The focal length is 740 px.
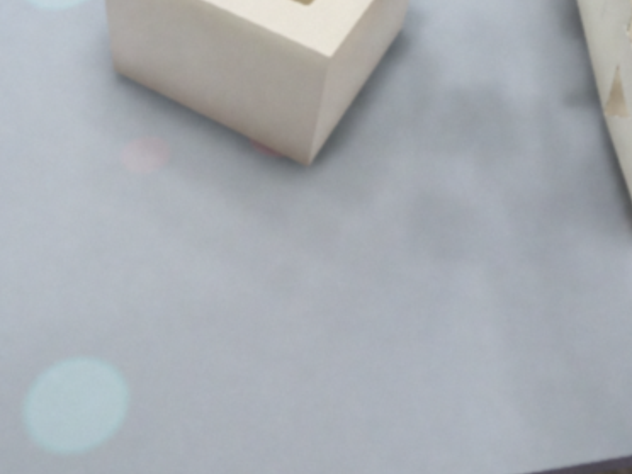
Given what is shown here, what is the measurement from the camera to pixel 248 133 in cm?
37.7

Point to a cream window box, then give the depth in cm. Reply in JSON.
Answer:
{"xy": [279, 16], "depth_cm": 31.5}

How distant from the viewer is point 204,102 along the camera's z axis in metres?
0.375

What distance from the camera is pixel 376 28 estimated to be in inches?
14.44

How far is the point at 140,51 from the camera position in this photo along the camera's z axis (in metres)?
0.367

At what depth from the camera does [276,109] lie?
351mm
